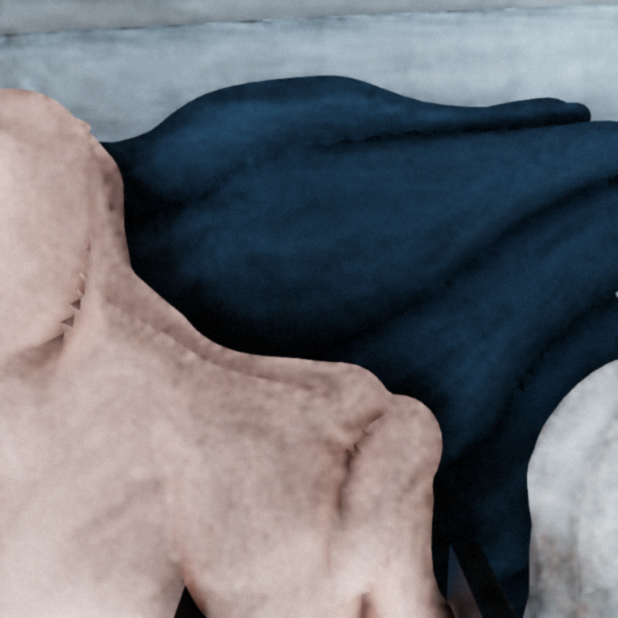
**Question:** To reach the surface at column 199, row 187, how far do I go left or right, up or down, forward or back, in cm? Use signs: + is right and down and forward.
**Answer:** [-3.6, -9.4, 2.0]

**Question:** left/right + up/down from the gripper's centerline to the surface at column 412, row 174
Report lengths in cm. Use signs: + is right and down.
**Answer:** [1.7, -9.7]

**Question:** How far should you strafe to line up with the surface at column 432, row 68, in cm? Use signs: + is right.
**Answer:** 3.3

**Question:** if the hand moves 10 centimetres straight ahead, does it still fall short of the surface at column 432, row 68
(yes/no)
**Answer:** No.

